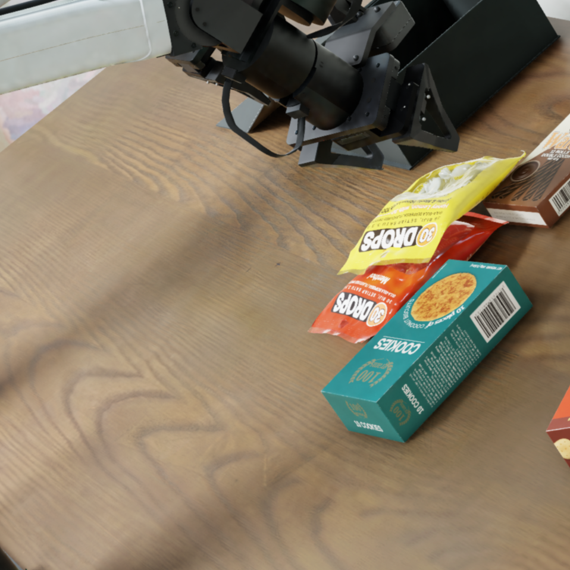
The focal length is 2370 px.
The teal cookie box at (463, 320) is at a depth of 1.81 m.
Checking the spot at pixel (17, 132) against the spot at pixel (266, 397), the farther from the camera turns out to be the spot at pixel (17, 132).
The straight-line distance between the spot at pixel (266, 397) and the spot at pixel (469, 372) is 0.23 m.
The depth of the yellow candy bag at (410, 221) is 1.96 m.
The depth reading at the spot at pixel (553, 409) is 1.71 m.
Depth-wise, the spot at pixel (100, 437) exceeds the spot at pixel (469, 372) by 0.28 m.
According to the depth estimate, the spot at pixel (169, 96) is 2.71 m from the camera.
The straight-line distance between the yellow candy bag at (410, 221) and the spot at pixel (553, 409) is 0.30 m.
